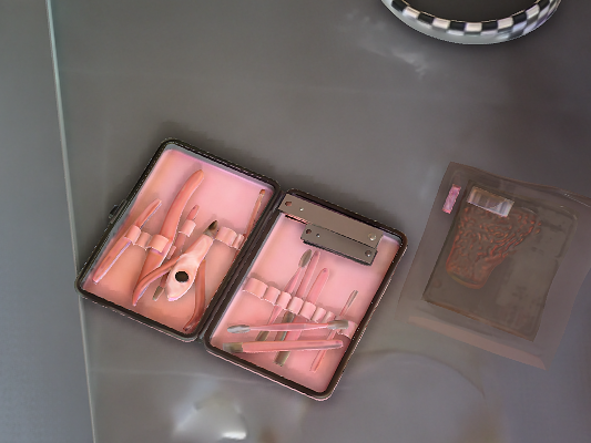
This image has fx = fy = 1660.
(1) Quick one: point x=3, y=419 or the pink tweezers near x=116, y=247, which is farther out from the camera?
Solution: point x=3, y=419
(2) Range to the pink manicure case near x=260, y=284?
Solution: 1.21 m
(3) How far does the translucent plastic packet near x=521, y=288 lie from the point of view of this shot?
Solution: 1.22 m
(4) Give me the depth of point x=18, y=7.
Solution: 1.92 m
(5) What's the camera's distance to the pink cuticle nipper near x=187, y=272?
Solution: 1.21 m
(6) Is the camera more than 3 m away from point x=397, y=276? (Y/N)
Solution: N
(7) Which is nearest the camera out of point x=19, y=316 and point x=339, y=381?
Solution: point x=339, y=381
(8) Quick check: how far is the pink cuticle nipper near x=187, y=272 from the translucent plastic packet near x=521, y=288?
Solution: 0.25 m
